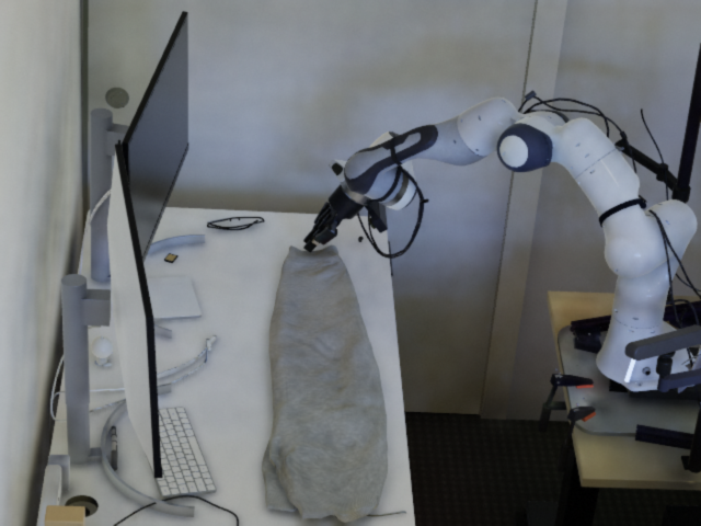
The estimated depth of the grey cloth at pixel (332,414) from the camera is 3.8 m.
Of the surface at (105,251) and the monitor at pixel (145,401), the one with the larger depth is the surface at (105,251).
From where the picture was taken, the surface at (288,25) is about 4.5 m away.
